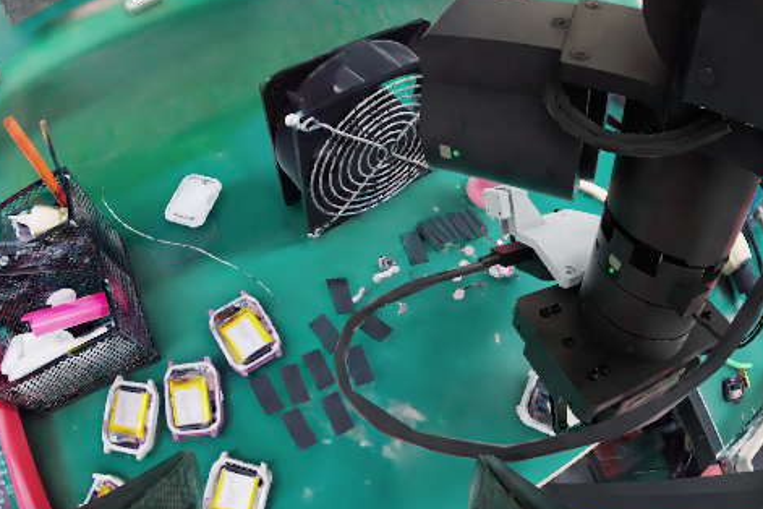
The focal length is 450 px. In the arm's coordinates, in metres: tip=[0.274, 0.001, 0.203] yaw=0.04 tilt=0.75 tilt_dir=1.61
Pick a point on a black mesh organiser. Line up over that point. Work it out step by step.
Black mesh organiser: pixel (99, 354)
Going straight down, the gripper lands at: (338, 474)
Gap right in the picture: about -0.140 m
Gap up in the picture: about 0.059 m
Picture right, in the arm's axes = (cos(yaw), sin(yaw)) = (cos(0.04), sin(0.04)) = (0.999, 0.040)
Picture up, in the arm's axes = (-sin(yaw), cos(yaw)) = (-0.040, 0.999)
Move = gap right * picture right + gap up * picture up = -0.140 * (0.999, 0.040) + 0.059 * (-0.040, 0.999) = (-0.142, 0.053) m
Target = tip + move = (0.274, 0.001) + (-0.142, 0.053) = (0.132, 0.054) m
Distance to move = sqrt((-0.142)^2 + 0.053^2) = 0.152 m
Lined up before the move (within 0.02 m)? 0.152 >= 0.02, so no
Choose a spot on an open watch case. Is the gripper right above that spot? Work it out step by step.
Open watch case: pixel (187, 394)
Going straight down, the gripper lands at: (338, 474)
Gap right in the picture: about -0.093 m
Gap up in the picture: about 0.045 m
Picture right, in the arm's axes = (cos(yaw), sin(yaw)) = (cos(0.04), sin(0.04)) = (0.999, 0.040)
Picture up, in the arm's axes = (-sin(yaw), cos(yaw)) = (-0.040, 0.999)
Move = gap right * picture right + gap up * picture up = -0.093 * (0.999, 0.040) + 0.045 * (-0.040, 0.999) = (-0.095, 0.041) m
Target = tip + move = (0.274, 0.001) + (-0.095, 0.041) = (0.179, 0.042) m
Distance to move = sqrt((-0.095)^2 + 0.041^2) = 0.103 m
Lined up (within 0.02 m)? 0.103 >= 0.02, so no
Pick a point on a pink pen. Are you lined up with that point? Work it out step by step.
Pink pen: pixel (75, 312)
Going straight down, the gripper lands at: (338, 474)
Gap right in the picture: about -0.165 m
Gap up in the picture: about 0.086 m
Picture right, in the arm's axes = (cos(yaw), sin(yaw)) = (cos(0.04), sin(0.04)) = (0.999, 0.040)
Picture up, in the arm's axes = (-sin(yaw), cos(yaw)) = (-0.040, 0.999)
Move = gap right * picture right + gap up * picture up = -0.165 * (0.999, 0.040) + 0.086 * (-0.040, 0.999) = (-0.168, 0.079) m
Target = tip + move = (0.274, 0.001) + (-0.168, 0.079) = (0.106, 0.080) m
Distance to move = sqrt((-0.168)^2 + 0.079^2) = 0.186 m
Lined up (within 0.02 m)? 0.186 >= 0.02, so no
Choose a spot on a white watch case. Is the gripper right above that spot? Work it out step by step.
White watch case: pixel (119, 432)
Going straight down, the gripper lands at: (338, 474)
Gap right in the picture: about -0.139 m
Gap up in the picture: about 0.017 m
Picture right, in the arm's axes = (cos(yaw), sin(yaw)) = (cos(0.04), sin(0.04)) = (0.999, 0.040)
Picture up, in the arm's axes = (-sin(yaw), cos(yaw)) = (-0.040, 0.999)
Move = gap right * picture right + gap up * picture up = -0.139 * (0.999, 0.040) + 0.017 * (-0.040, 0.999) = (-0.140, 0.011) m
Target = tip + move = (0.274, 0.001) + (-0.140, 0.011) = (0.134, 0.012) m
Distance to move = sqrt((-0.140)^2 + 0.011^2) = 0.140 m
Lined up (within 0.02 m)? 0.140 >= 0.02, so no
